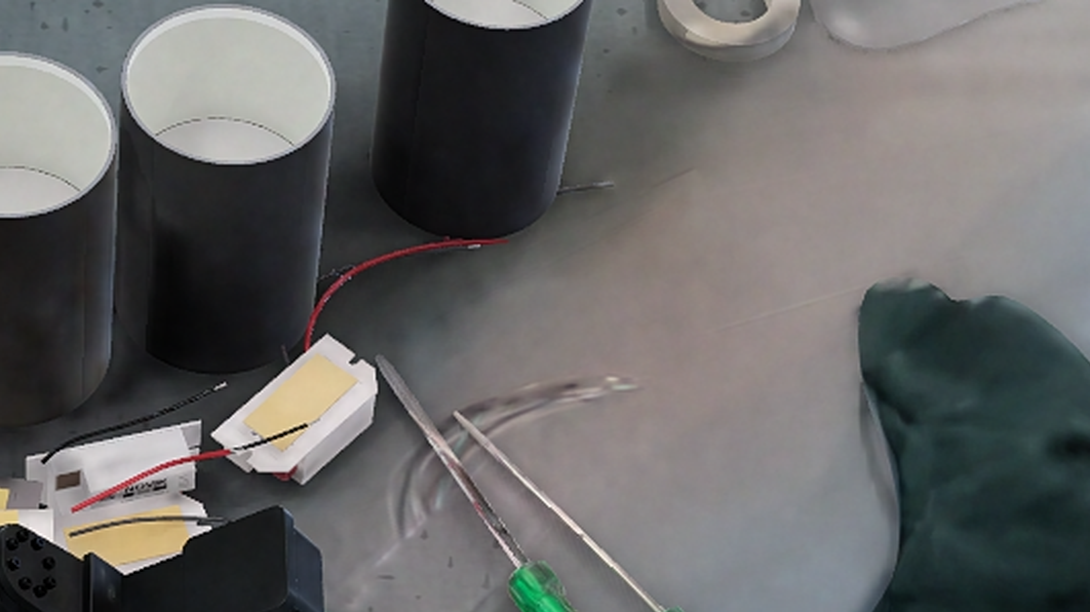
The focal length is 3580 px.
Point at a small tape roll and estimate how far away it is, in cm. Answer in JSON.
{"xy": [713, 35], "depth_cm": 201.0}
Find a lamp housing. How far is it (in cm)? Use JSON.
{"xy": [446, 81], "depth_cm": 182.2}
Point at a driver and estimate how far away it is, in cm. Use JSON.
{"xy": [87, 469], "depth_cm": 175.0}
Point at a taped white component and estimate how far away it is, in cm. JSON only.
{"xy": [317, 374], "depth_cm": 181.8}
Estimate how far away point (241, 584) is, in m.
1.338
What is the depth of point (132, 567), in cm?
173.6
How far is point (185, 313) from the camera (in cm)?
180.6
